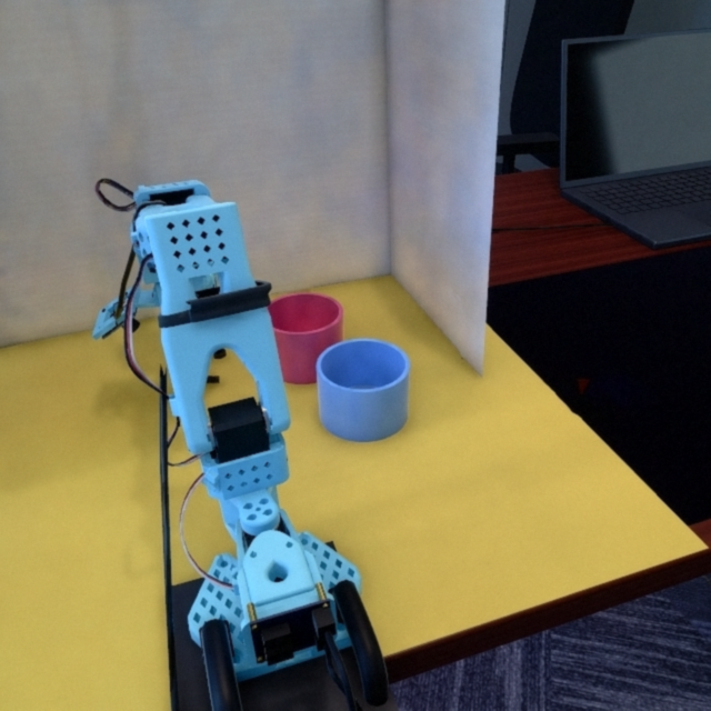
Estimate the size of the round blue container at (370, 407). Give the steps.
Real span ≈ 7.8 cm
Edges: (317, 390), (408, 390)
Apparent span = 408 - 317 = 91 px
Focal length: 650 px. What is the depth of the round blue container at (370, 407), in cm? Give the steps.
Distance from the camera = focal length × real span / apparent span = 650 × 7.8 / 91 = 55.7 cm
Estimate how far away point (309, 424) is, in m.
0.575
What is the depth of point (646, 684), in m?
1.121
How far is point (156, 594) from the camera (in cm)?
43.2
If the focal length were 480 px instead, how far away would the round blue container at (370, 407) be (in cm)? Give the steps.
Distance from the camera = focal length × real span / apparent span = 480 × 7.8 / 91 = 41.1 cm
